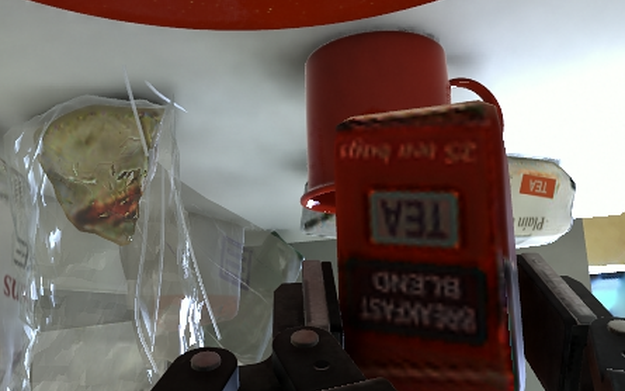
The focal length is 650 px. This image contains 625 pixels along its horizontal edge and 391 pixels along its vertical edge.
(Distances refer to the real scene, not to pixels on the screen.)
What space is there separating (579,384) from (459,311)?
2.9 centimetres

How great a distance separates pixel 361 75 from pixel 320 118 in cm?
3.1

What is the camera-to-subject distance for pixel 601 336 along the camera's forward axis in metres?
0.124

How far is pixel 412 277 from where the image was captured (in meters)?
0.138

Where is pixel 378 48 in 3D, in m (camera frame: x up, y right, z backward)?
(0.073, 0.033, -0.325)

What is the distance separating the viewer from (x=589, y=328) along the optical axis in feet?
0.420

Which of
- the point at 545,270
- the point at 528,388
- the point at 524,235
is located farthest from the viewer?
the point at 528,388

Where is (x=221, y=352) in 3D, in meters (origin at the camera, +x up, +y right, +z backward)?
(-0.029, -0.017, -0.122)

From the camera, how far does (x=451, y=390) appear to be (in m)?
0.132

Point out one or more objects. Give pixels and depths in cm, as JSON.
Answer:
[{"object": "red box", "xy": [393, 245], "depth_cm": 14.1}]

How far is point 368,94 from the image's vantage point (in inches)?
12.64

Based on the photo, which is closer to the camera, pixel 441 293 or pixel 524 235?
pixel 441 293

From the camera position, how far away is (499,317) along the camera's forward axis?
132mm

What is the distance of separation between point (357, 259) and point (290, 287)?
0.080 ft

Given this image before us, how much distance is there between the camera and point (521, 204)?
600 mm

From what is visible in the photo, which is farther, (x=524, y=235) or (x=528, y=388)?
(x=528, y=388)

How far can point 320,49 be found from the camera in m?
0.341

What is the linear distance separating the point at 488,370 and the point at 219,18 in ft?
0.602
